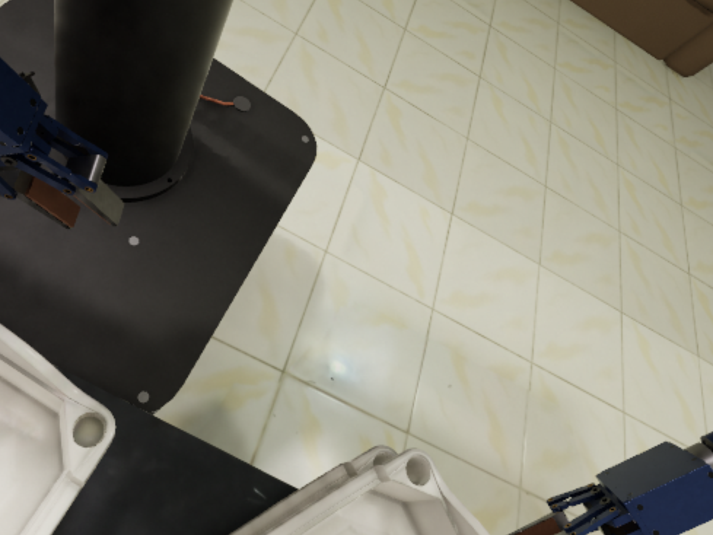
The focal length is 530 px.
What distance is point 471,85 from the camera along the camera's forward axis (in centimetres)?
173.4

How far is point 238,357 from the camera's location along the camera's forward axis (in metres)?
1.04

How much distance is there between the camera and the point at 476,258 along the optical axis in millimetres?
1445

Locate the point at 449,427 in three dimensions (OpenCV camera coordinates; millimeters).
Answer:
(199, 348, 1214)

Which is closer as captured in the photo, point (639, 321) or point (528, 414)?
point (528, 414)

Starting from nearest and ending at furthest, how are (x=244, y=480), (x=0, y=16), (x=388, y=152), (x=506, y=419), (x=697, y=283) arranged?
1. (x=244, y=480)
2. (x=0, y=16)
3. (x=506, y=419)
4. (x=388, y=152)
5. (x=697, y=283)

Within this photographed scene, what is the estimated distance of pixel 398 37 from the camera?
1658 mm

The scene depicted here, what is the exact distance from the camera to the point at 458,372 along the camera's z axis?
4.201 feet

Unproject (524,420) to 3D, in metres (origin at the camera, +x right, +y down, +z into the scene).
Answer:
(0.388, 0.356, 1.319)

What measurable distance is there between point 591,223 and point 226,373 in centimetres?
126.8

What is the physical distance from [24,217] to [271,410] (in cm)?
60.6

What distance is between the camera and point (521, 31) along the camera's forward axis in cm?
200.9

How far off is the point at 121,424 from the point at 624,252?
64.90 inches

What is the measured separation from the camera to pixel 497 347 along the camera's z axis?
4.477 ft

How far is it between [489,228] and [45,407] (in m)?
1.25

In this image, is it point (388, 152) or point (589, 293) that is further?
point (589, 293)

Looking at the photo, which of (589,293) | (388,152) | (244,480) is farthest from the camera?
(589,293)

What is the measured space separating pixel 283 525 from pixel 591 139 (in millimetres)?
1842

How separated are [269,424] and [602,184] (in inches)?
55.92

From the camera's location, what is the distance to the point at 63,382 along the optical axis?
42.6 centimetres

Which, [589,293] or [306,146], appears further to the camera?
[589,293]

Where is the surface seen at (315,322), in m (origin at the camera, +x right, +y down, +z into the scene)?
(-0.091, 0.118, 1.150)

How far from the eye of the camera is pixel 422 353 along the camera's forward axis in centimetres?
125.2
